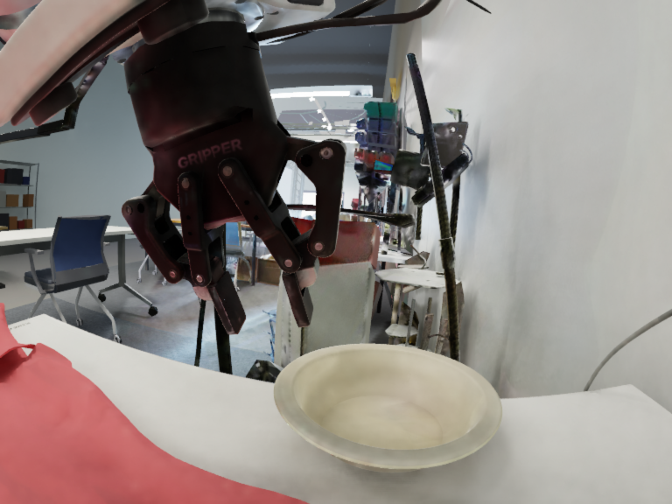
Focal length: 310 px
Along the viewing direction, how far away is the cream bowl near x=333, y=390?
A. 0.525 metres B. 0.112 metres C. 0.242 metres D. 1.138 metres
C
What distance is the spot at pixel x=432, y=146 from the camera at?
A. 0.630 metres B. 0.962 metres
A
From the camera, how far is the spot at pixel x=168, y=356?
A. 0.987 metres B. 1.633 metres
B
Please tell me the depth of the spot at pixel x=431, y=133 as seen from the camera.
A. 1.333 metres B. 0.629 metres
B
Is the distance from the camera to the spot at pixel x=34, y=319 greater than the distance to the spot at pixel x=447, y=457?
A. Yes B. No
A
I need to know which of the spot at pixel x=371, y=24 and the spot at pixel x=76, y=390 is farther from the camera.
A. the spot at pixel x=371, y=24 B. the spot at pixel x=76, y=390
B
